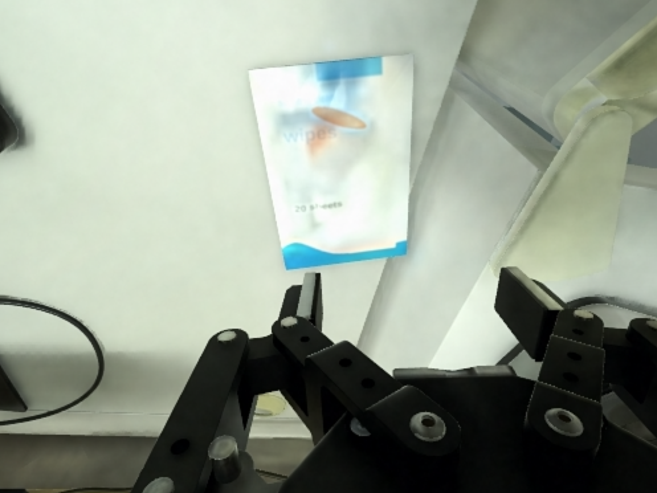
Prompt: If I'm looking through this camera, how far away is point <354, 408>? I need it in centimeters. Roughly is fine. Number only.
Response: 8

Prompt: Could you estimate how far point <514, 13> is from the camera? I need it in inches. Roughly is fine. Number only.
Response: 11

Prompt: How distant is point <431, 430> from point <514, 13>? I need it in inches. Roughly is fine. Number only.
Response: 13

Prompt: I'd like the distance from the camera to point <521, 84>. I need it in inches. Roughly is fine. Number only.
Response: 9

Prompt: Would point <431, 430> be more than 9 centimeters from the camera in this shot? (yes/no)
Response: No

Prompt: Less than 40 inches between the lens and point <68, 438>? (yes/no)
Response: Yes

